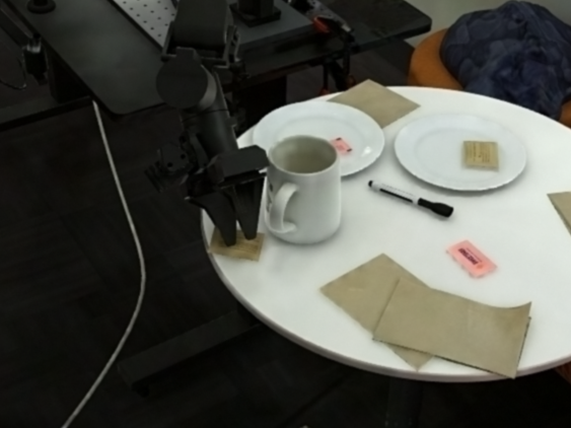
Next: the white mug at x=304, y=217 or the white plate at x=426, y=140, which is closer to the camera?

The white mug

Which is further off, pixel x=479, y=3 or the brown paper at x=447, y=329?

Pixel x=479, y=3

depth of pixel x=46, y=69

Around 1.08 m

